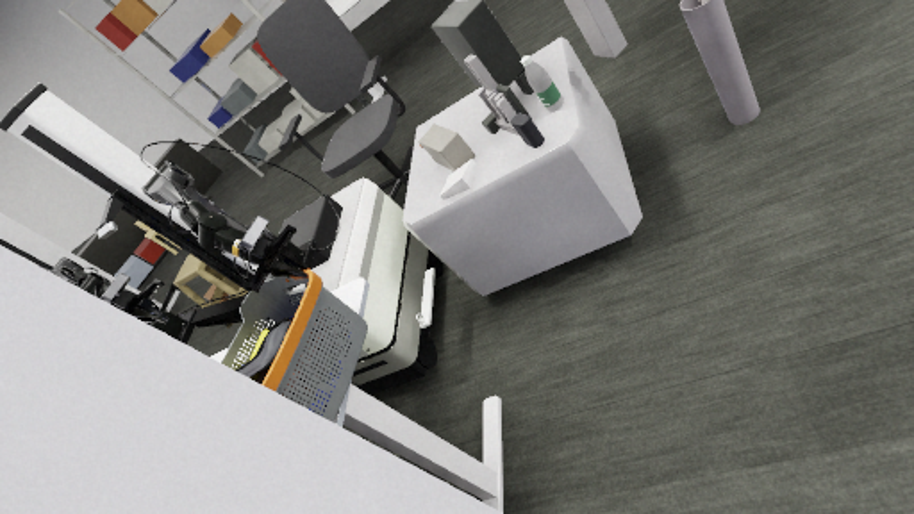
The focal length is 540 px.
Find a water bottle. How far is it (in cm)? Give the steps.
Pixel: (547, 91)
Edge pixels: (523, 57), (558, 108)
Apparent size = √((558 - 523)² + (108 - 57)²) = 62 px
Real size ≈ 19.4 cm
Distance = focal length × real size / apparent size = 540 × 19.4 / 62 = 169.0 cm
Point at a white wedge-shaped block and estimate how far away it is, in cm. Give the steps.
Pixel: (463, 181)
Edge pixels: (440, 196), (478, 168)
Apparent size = √((478 - 440)² + (196 - 168)²) = 47 px
Real size ≈ 15.6 cm
Distance = focal length × real size / apparent size = 540 × 15.6 / 47 = 179.2 cm
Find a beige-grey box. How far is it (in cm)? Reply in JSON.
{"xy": [447, 145], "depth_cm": 176.0}
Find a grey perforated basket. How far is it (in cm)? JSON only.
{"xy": [315, 300], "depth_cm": 110.5}
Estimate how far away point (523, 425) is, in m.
1.726
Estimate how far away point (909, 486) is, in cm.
108.8
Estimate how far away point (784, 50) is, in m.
1.985
